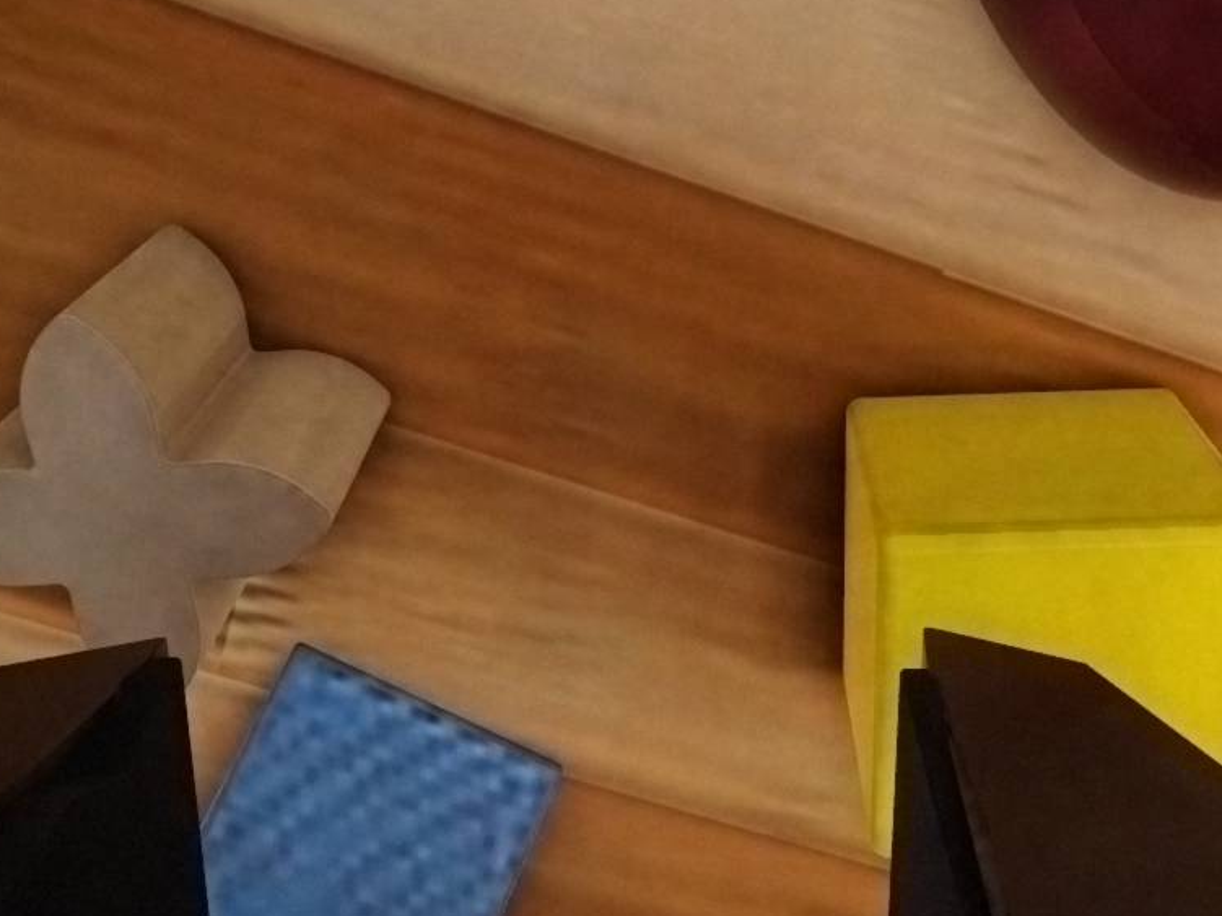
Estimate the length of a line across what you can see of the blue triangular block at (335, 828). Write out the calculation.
Physical span ≈ 2.9 cm
Edges: (224, 782), (507, 901)
Span in pixels = sqrt((507 - 224)^2 + (901 - 782)^2) = 307 px
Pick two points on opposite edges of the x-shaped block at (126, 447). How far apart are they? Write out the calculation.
Physical span ≈ 2.3 cm
Edges: (22, 369), (283, 566)
Span in pixels = sqrt((283 - 22)^2 + (566 - 369)^2) = 327 px
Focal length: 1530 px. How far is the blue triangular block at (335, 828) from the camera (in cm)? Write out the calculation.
Depth = focal length * physical span / span in pixels = 1530 * 2.9 / 307 = 14.5 cm
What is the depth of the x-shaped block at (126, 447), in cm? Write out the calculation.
Depth = focal length * physical span / span in pixels = 1530 * 2.3 / 327 = 10.8 cm
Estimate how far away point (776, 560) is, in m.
0.144
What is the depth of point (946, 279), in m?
0.132
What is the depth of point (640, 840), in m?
0.159
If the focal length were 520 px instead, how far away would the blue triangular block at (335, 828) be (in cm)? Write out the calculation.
Depth = focal length * physical span / span in pixels = 520 * 2.9 / 307 = 4.9 cm
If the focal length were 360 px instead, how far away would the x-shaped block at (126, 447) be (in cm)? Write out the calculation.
Depth = focal length * physical span / span in pixels = 360 * 2.3 / 327 = 2.5 cm
